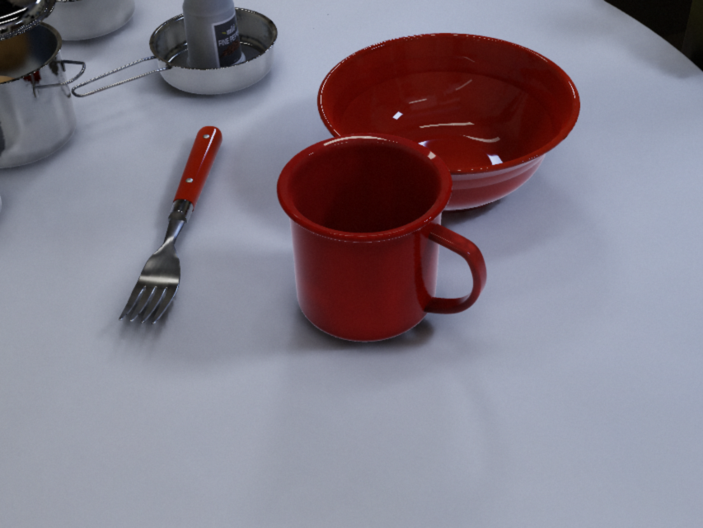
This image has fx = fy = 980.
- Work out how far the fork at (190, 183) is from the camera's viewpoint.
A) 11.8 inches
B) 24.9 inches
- B
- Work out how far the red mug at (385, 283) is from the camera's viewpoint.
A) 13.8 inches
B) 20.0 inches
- B
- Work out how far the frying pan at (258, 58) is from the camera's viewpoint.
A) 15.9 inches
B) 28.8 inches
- B
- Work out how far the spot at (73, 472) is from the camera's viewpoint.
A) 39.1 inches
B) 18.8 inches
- B
